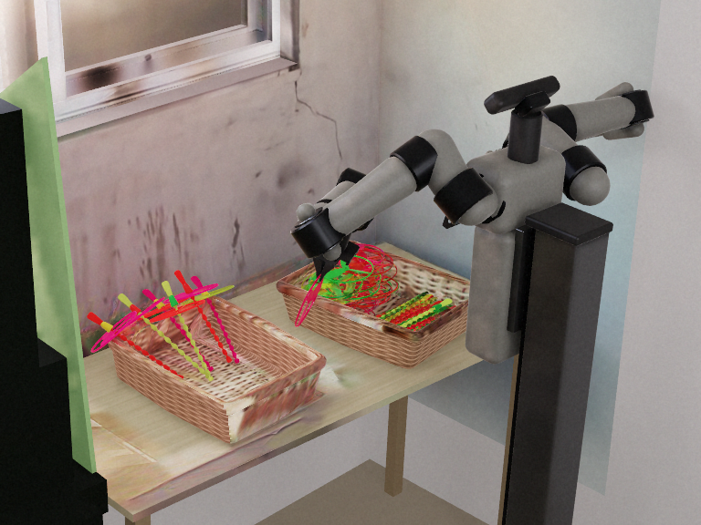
> How far away does the finished toy at <114, 333> sit from the point where this was shot (meters)?
3.01 m.
> Do you think the surface at <528, 200> or the surface at <416, 309> is closer to the camera?
The surface at <528, 200>.
> How distant is the surface at <416, 309> from the finished toy at <114, 333> (meters)?
0.73 m.
> distance camera the surface at <525, 178>
[meters]
2.64 m.
> the depth at the surface at <580, 119> (meters)?
2.86 m.
> what depth is the surface at <564, 423> at
[meters]
2.77 m.
> What's the depth to the surface at <549, 355> (meters)?
2.71 m.
